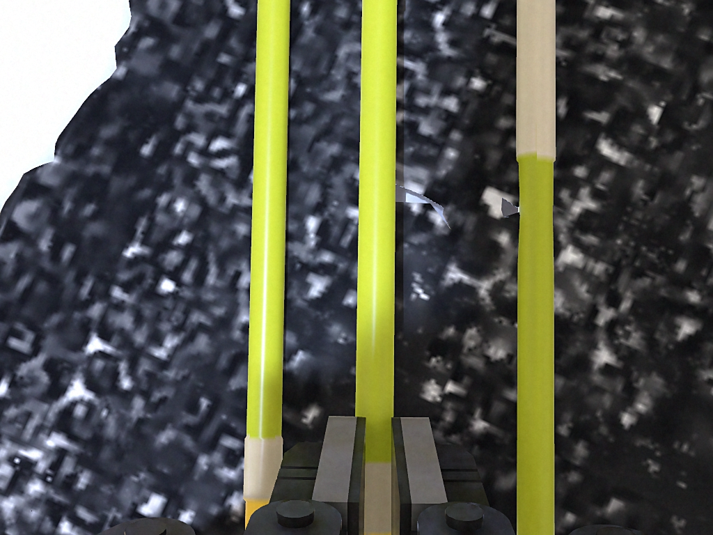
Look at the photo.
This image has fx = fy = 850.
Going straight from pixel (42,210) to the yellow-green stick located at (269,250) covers 5.3 cm.
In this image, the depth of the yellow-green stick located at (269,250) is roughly 17.2 cm.
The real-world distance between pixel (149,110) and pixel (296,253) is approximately 4.6 cm.
